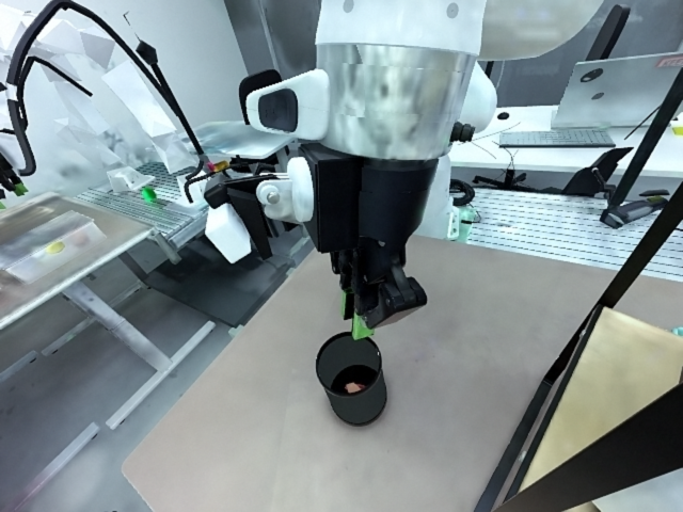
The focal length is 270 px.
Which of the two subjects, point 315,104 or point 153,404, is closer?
point 315,104

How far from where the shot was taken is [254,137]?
1694 mm

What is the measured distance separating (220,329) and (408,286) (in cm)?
169.0

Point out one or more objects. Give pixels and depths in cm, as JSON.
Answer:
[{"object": "keyboard", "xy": [584, 142], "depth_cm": 92.2}, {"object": "black pen holder", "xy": [351, 409], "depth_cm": 31.6}]

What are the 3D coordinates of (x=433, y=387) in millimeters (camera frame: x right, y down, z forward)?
(127, 181, 372)

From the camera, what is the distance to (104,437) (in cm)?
125.6

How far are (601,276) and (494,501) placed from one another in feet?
1.314

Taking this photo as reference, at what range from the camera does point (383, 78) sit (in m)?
0.123

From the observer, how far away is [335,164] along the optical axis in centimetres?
14.8

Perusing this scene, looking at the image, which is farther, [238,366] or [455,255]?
[455,255]

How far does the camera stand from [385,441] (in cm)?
33.5

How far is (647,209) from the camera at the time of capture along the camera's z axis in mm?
713

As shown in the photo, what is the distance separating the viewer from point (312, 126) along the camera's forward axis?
154 mm

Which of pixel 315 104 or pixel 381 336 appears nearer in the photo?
pixel 315 104

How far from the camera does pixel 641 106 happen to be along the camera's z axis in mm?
887

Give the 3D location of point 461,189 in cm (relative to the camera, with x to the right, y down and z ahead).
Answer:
(43.6, -24.2, 98.4)

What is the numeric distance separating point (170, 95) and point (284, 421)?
5.570ft

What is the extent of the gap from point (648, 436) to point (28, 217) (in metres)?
2.128
